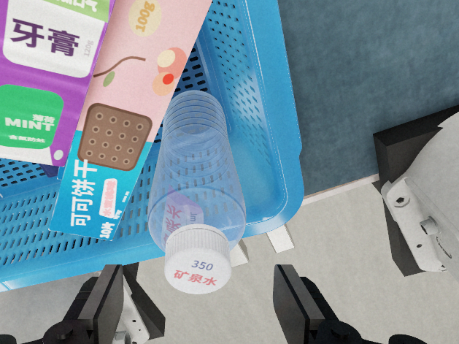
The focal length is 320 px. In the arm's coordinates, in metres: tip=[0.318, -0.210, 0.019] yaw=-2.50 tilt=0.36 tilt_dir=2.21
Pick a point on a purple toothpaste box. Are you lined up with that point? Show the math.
Purple toothpaste box: pixel (36, 41)
Going straight down, the gripper lands at: (197, 267)
Gap right in the picture ~ -0.077 m
Gap up in the picture ~ 0.090 m
Picture right, in the arm's axes = (cos(yaw), sin(yaw)) = (cos(-2.50), sin(-2.50)) = (-0.801, -0.598)
Picture up, in the arm's axes = (-sin(yaw), cos(yaw)) = (0.598, -0.801)
Move = gap right * picture right + gap up * picture up = -0.077 * (-0.801, -0.598) + 0.090 * (0.598, -0.801) = (0.115, -0.026) m
Goal = tip + move = (0.318, -0.210) + (0.115, -0.026) = (0.433, -0.236) m
Distance to move = sqrt(0.115**2 + (-0.026)**2) = 0.118 m
Lined up (within 0.02 m)? 0.118 >= 0.02, so no
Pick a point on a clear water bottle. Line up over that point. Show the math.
Clear water bottle: pixel (198, 169)
Going straight down, the gripper lands at: (197, 267)
Gap right in the picture ~ 0.001 m
Gap up in the picture ~ 0.024 m
Picture right, in the arm's axes = (cos(yaw), sin(yaw)) = (cos(-2.50), sin(-2.50)) = (-0.801, -0.598)
Picture up, in the arm's axes = (-sin(yaw), cos(yaw)) = (0.598, -0.801)
Move = gap right * picture right + gap up * picture up = 0.001 * (-0.801, -0.598) + 0.024 * (0.598, -0.801) = (0.014, -0.020) m
Goal = tip + move = (0.318, -0.210) + (0.014, -0.020) = (0.332, -0.230) m
Distance to move = sqrt(0.014**2 + (-0.020)**2) = 0.024 m
Lined up to begin with (within 0.02 m)? 0.024 >= 0.02, so no
